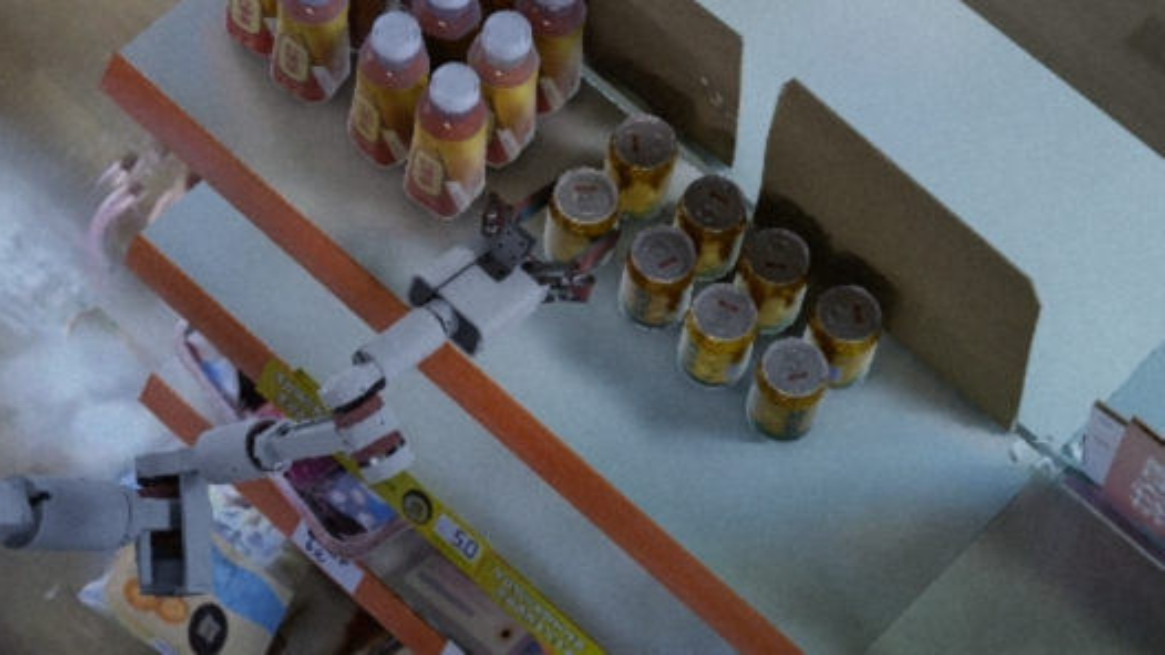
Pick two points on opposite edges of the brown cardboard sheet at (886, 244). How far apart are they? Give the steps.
True size ≈ 30.5 cm
Edges: (766, 143), (1027, 363)
Size in the image = √((1027 - 766)² + (363 - 143)²) = 341 px
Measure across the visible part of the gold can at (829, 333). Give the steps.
True size ≈ 6.4 cm
Edges: (806, 325), (874, 348)
Size in the image = √((874 - 806)² + (348 - 325)²) = 72 px
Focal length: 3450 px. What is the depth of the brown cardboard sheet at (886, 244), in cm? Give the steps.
Distance = focal length · true size / size in the image = 3450 · 30.5 / 341 = 308.6 cm
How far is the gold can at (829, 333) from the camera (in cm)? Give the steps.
Distance = focal length · true size / size in the image = 3450 · 6.4 / 72 = 306.7 cm
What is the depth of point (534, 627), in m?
3.42
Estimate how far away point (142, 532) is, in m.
3.19
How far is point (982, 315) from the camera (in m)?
3.02
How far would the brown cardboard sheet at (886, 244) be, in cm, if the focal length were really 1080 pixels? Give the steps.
Distance = focal length · true size / size in the image = 1080 · 30.5 / 341 = 96.6 cm
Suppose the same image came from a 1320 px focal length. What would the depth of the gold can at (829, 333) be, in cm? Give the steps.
Distance = focal length · true size / size in the image = 1320 · 6.4 / 72 = 117.3 cm
